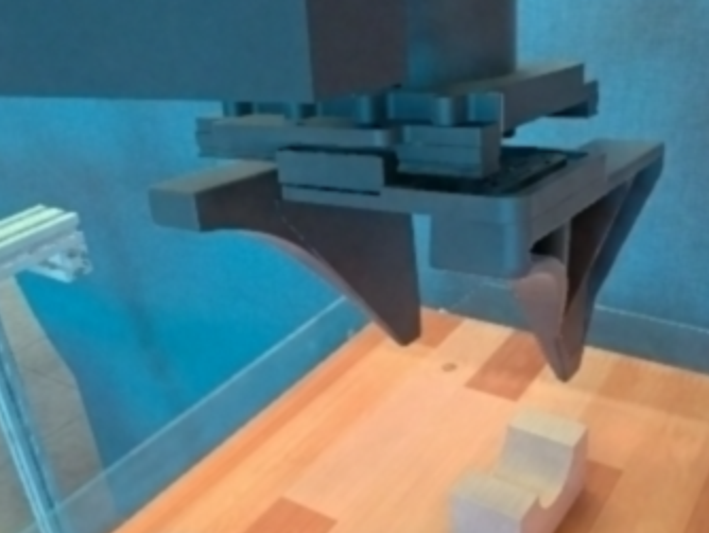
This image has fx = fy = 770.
**Question:** How far are the surface at (347, 54) and the pale wooden block at (497, 508) from each other, in centimetres? No need to be exact.
**Answer:** ~20 cm

**Question:** Report the point-to-point distance between the surface at (35, 368) and the surface at (457, 345). Give it in centimetres. No need to be exact.
**Answer:** ~128 cm

**Question:** please estimate depth for the pale wooden block at (497, 508)
Give it in centimetres. No need to be exact.
**Answer:** ~27 cm

**Question:** Between the surface at (705, 300) and the surface at (100, 268), how far is it, in centimetres? No need to be exact.
**Answer:** ~58 cm

**Question:** Need depth of the surface at (347, 54) from the camera. Give it in centimetres. No need to be exact.
**Answer:** ~11 cm

**Question:** Depth order question: does the surface at (705, 300) come after the surface at (506, 92) going away from the camera?
**Answer:** yes

